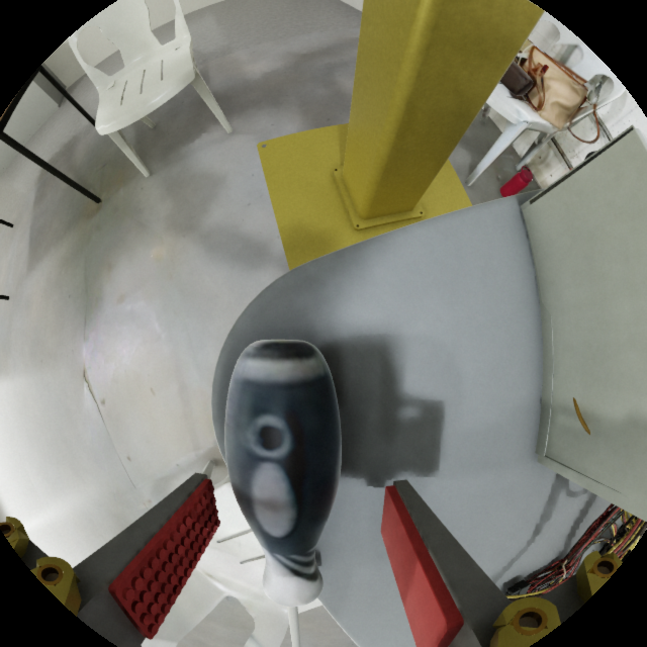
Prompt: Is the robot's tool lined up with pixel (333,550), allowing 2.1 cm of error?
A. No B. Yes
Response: A

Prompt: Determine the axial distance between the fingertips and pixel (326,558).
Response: 2.6 cm

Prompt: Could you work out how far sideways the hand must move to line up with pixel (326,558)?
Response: right 1.0 cm

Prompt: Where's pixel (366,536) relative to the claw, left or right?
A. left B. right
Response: B

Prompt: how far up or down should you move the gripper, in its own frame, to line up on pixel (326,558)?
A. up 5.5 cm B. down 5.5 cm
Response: B

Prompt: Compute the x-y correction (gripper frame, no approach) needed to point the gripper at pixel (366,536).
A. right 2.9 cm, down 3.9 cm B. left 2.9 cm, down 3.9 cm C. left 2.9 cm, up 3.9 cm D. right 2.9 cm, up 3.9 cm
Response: A

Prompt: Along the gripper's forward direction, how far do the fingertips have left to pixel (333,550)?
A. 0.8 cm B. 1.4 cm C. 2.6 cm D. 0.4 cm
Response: C

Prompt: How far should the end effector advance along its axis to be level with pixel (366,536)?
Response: 2.6 cm

